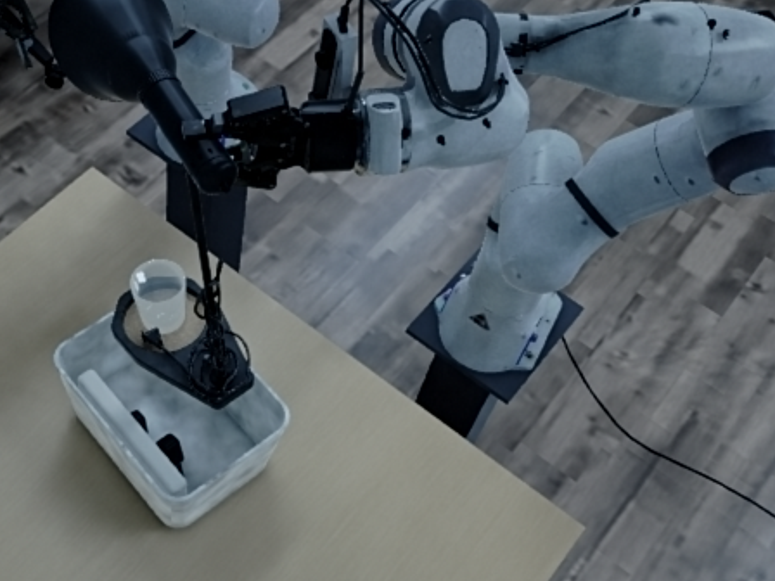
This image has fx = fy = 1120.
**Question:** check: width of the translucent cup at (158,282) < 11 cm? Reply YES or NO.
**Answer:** YES.

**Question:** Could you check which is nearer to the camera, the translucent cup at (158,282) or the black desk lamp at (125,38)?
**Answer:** The black desk lamp.

